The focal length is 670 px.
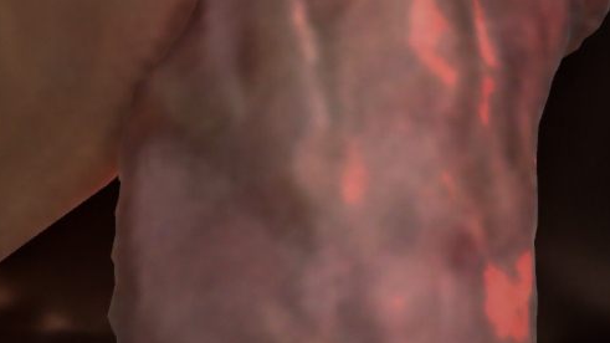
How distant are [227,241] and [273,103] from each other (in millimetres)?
21

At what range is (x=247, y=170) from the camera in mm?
101

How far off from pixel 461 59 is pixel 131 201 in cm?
5.3

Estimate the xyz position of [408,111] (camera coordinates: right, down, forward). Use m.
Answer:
(0.015, -0.008, 0.095)

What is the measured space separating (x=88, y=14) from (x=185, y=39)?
15mm

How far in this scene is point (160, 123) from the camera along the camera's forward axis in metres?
0.101

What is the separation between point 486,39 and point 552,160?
0.067 meters

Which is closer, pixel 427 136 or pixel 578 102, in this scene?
pixel 427 136

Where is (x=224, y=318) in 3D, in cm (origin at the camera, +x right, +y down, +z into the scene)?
(-1.1, 2.0, 9.1)

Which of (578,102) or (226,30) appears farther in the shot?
(578,102)

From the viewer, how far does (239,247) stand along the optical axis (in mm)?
95

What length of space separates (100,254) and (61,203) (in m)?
0.049

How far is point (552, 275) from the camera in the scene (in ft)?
0.499

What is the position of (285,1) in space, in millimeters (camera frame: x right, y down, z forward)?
(-3, -25, 100)

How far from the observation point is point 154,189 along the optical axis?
0.096m

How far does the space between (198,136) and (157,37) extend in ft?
0.058

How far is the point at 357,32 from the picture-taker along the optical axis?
97mm

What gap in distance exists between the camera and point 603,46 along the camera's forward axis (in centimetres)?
15.3

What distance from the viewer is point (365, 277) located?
9.7 centimetres

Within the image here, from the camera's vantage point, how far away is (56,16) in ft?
0.325
